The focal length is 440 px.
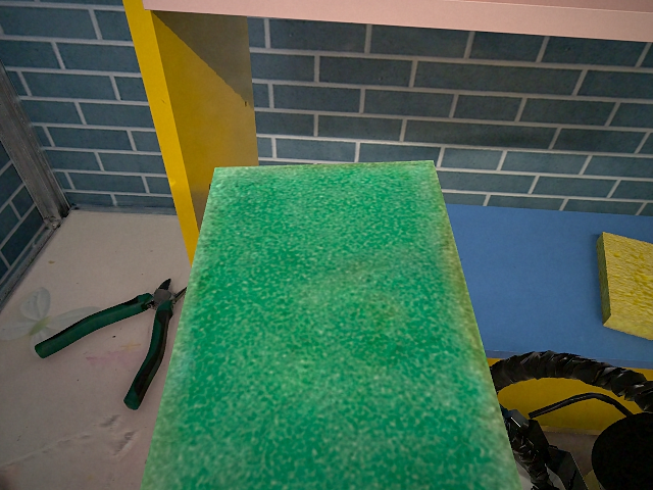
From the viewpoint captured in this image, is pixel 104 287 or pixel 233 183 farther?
pixel 104 287

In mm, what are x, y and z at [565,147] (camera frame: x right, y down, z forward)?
(346, -141, 632)

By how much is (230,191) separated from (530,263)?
15.58 inches

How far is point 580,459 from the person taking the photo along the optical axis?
448mm

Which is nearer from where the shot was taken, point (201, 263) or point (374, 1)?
point (201, 263)

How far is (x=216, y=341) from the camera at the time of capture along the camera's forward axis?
0.323 ft

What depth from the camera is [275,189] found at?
0.132m

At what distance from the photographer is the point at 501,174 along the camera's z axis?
669 mm

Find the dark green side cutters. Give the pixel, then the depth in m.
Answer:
(157, 351), 0.500 m

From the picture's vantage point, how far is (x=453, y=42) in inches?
21.21

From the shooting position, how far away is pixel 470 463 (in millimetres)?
81

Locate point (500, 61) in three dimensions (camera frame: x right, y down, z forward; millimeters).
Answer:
(220, -232, 552)

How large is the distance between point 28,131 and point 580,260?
2.437ft

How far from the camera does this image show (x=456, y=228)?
48.3 centimetres

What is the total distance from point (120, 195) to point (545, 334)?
2.166 ft

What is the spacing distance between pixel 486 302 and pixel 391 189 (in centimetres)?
31.4

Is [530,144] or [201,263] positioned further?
[530,144]

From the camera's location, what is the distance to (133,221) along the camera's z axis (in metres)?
0.689
